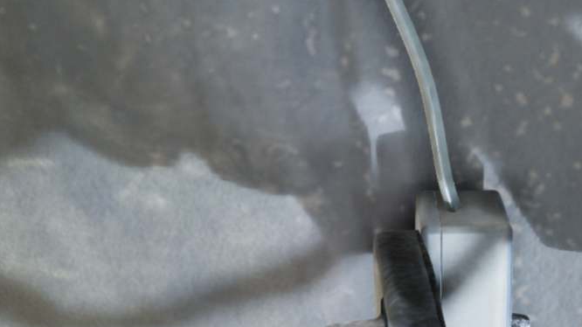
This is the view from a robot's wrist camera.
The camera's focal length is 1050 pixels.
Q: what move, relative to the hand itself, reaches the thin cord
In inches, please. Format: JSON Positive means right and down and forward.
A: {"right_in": -0.6, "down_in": -1.4, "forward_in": 0.2}
